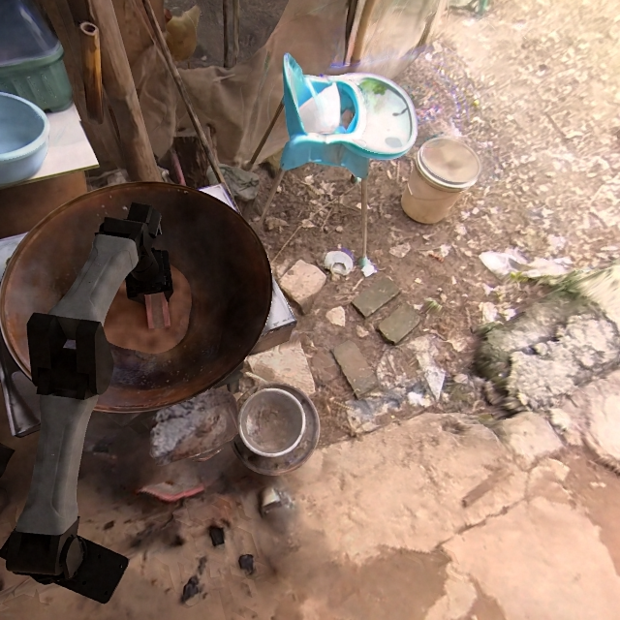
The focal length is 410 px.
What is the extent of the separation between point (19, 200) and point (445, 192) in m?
1.670

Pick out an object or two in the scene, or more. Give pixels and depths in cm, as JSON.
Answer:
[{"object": "beige bucket", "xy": [424, 189], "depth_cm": 197.3}, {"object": "white board", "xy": [65, 131], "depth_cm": 107.4}, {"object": "wooden post", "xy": [126, 113], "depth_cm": 121.7}, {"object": "round container", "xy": [271, 411], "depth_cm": 125.7}, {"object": "high chair", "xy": [386, 119], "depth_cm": 155.0}]

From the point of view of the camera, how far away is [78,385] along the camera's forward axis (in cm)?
58.4

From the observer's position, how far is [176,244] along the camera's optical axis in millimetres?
985

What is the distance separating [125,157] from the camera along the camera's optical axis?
1.410 metres

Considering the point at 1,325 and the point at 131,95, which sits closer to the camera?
the point at 1,325

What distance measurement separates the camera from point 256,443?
120.2 cm

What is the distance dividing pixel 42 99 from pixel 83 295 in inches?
30.99

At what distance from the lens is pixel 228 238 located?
3.134 ft

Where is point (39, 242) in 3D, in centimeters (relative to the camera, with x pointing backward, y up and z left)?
(-85.0, 14.1, 56.6)

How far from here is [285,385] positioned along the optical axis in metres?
1.297

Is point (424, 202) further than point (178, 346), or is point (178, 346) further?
point (424, 202)

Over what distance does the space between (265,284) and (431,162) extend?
1.409 meters

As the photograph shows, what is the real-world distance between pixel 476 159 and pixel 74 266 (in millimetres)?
1836

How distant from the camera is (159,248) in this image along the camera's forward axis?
983 millimetres

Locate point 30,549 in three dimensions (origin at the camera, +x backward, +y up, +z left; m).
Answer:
(-0.572, -0.337, 0.393)

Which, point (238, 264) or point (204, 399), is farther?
point (204, 399)

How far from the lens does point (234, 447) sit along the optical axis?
1.192 metres
